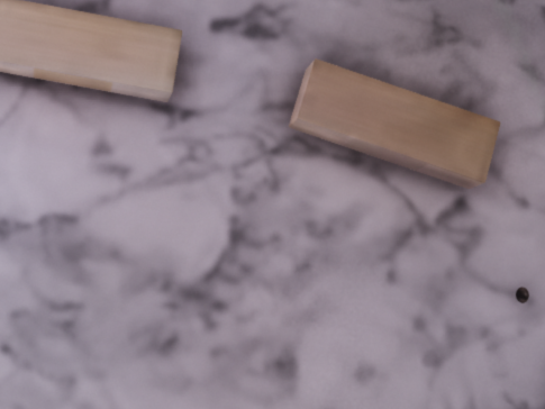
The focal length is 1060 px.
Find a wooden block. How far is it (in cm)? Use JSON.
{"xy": [375, 130], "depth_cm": 39.9}
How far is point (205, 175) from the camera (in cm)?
40.6
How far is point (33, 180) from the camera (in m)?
0.400
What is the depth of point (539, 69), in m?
0.426
